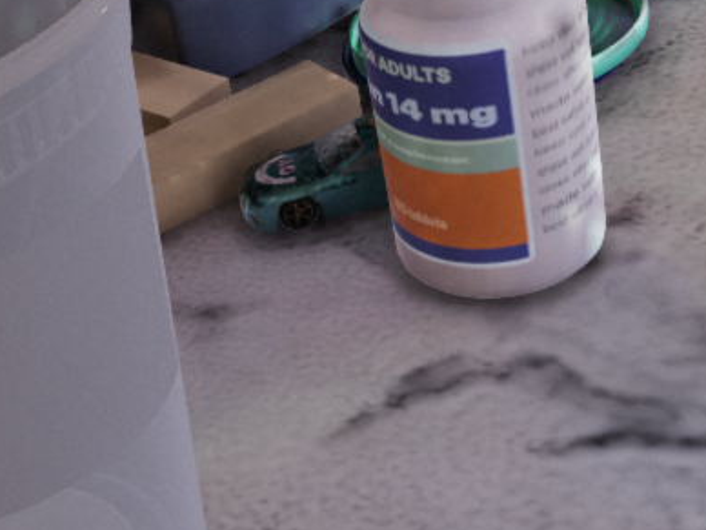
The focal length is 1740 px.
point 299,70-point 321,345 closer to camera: Point 321,345
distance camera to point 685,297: 411 millimetres
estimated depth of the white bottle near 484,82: 385 millimetres
